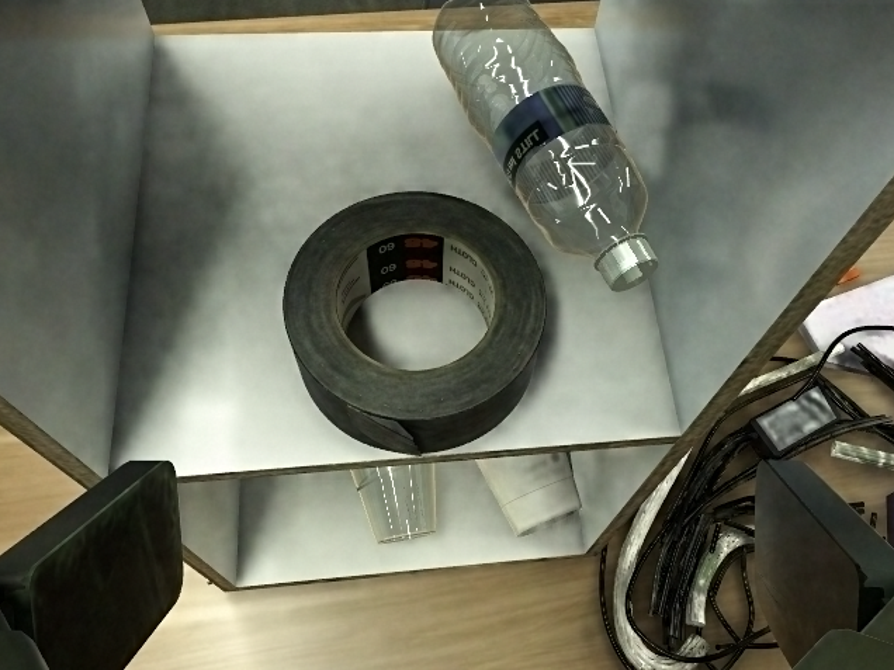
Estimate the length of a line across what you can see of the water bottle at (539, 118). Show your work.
Real size ≈ 6.3 cm
Edge pixels: (489, 149), (587, 90)
Size in the image = √((587 - 489)² + (149 - 90)²) = 114 px
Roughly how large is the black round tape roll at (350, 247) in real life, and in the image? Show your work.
Real size ≈ 13.4 cm
Edge pixels: (378, 195), (461, 445)
Size in the image = √((461 - 378)² + (445 - 195)²) = 263 px
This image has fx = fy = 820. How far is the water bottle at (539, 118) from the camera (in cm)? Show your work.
Depth = focal length · real size / size in the image = 820 · 6.3 / 114 = 45.3 cm
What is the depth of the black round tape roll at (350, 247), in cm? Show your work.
Depth = focal length · real size / size in the image = 820 · 13.4 / 263 = 41.8 cm
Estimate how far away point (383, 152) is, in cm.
49.6
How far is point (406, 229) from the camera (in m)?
0.416
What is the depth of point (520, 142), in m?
0.441
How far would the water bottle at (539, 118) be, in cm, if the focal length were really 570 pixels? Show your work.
Depth = focal length · real size / size in the image = 570 · 6.3 / 114 = 31.5 cm
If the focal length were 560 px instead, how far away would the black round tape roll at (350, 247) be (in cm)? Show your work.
Depth = focal length · real size / size in the image = 560 · 13.4 / 263 = 28.5 cm
